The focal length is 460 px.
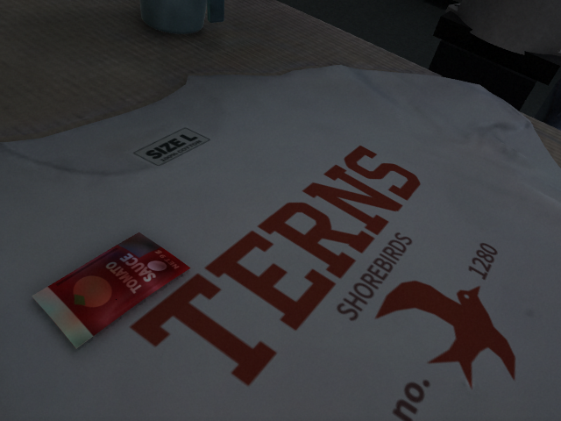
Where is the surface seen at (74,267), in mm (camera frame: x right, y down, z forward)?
(-107, 29, 245)

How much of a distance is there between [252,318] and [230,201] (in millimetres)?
91

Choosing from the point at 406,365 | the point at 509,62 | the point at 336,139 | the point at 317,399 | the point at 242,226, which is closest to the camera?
the point at 317,399

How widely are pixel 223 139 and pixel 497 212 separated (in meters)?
0.219

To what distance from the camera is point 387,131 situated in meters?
0.414

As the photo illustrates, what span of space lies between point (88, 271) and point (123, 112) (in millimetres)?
164

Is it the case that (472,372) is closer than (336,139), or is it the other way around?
(472,372)

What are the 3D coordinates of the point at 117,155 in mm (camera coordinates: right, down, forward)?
(-110, -37, 317)

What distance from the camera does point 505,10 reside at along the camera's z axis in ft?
1.920

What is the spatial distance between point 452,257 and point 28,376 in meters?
0.248

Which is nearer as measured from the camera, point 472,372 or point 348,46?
point 472,372

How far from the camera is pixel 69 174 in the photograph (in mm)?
292

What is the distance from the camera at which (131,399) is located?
0.200 m

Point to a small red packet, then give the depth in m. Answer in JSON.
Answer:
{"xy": [119, 270], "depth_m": 0.239}

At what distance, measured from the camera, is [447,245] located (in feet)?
1.028

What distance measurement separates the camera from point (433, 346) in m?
0.249

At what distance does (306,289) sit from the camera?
0.262 m

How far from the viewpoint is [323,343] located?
23.8cm
